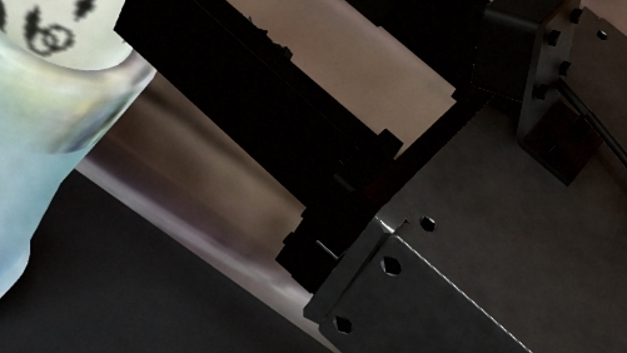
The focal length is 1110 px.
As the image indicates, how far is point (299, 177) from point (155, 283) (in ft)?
1.056

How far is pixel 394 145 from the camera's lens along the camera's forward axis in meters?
0.280

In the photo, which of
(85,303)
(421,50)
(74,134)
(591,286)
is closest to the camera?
(591,286)

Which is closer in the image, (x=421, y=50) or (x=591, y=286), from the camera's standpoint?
(x=591, y=286)

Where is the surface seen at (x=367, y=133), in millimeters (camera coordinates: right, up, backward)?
(14, 11, -286)

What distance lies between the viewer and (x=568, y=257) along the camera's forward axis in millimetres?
277

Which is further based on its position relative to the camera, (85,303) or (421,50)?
(85,303)

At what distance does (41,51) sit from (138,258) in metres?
0.221

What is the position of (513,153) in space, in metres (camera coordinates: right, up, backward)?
(0.053, 0.006, -0.294)

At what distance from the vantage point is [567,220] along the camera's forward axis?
0.285 meters

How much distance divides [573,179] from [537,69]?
3.2 centimetres

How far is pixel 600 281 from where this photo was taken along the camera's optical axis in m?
0.276

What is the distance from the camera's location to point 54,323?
0.549m

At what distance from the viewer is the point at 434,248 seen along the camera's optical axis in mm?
259

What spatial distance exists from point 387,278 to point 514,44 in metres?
0.070

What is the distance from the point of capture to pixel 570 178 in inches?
11.56

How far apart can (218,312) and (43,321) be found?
10.6cm

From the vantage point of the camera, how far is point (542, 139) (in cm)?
29.9

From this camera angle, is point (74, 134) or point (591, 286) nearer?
point (591, 286)

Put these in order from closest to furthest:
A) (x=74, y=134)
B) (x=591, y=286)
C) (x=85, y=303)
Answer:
(x=591, y=286) → (x=74, y=134) → (x=85, y=303)

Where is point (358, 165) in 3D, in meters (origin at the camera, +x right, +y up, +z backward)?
(0.011, 0.003, -0.270)

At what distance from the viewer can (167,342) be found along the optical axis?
58.1 cm
